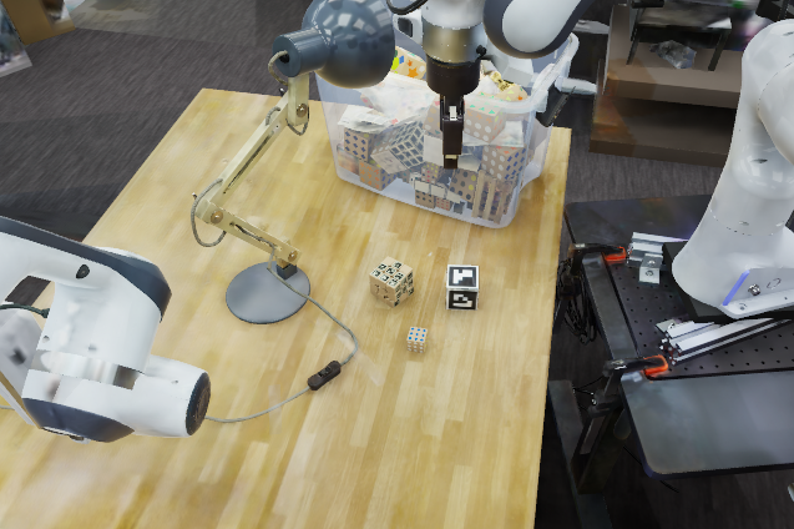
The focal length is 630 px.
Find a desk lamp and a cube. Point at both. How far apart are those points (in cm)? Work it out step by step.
Desk lamp: pixel (324, 43), depth ≈ 90.3 cm
Cube: pixel (389, 287), depth ≈ 108.3 cm
Difference in the image plane ≈ 34.8 cm
Depth difference = 108.3 − 90.3 = 18.0 cm
Total distance = √(difference in the image plane² + depth difference²) = √(34.8² + 18.0²) = 39.2 cm
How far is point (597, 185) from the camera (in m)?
2.497
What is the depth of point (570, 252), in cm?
115.9
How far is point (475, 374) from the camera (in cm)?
103.1
